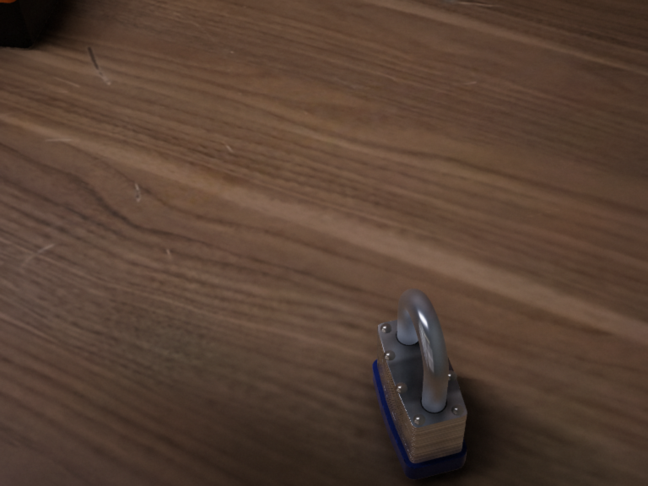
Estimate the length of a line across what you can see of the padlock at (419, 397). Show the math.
Real size ~ 6.3 cm
Edges: (397, 317), (441, 473)
Apparent size = sqrt((441 - 397)**2 + (473 - 317)**2) = 162 px
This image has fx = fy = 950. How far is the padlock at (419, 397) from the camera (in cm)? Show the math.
Depth = focal length * real size / apparent size = 950 * 6.3 / 162 = 36.9 cm
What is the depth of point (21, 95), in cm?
52.7
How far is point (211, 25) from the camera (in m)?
0.561
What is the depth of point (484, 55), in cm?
53.4
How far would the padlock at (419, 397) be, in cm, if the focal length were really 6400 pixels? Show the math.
Depth = focal length * real size / apparent size = 6400 * 6.3 / 162 = 248.9 cm
